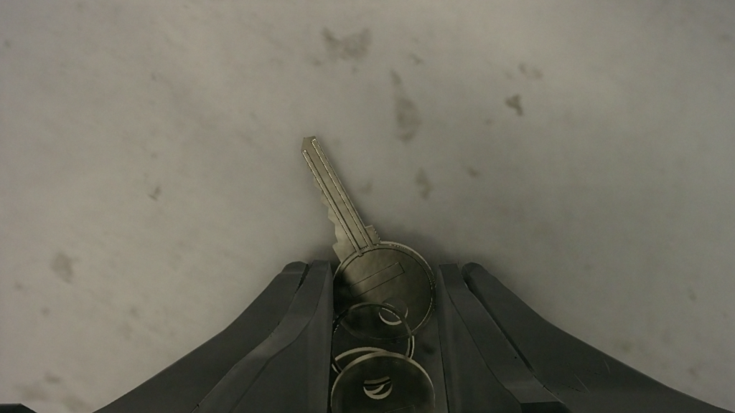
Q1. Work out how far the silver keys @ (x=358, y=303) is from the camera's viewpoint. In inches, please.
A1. 6 in or so.

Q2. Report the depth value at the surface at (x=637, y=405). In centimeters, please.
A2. Approximately 8 cm.

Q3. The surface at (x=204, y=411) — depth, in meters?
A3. I'd estimate 0.06 m.

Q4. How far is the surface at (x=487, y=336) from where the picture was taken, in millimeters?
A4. Looks like 102 mm.

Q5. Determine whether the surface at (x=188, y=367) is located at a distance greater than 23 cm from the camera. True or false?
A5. false

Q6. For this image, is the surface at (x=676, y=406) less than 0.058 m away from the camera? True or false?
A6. false

